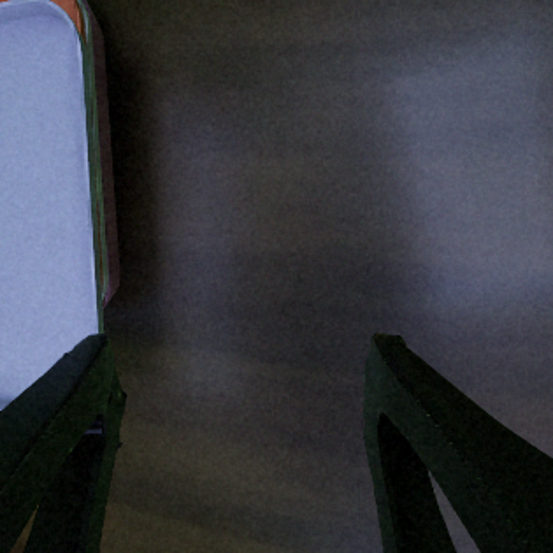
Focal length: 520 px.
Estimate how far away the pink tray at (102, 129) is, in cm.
33.8
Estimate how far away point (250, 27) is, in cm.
33.1
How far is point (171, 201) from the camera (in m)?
0.371
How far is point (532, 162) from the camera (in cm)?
29.3
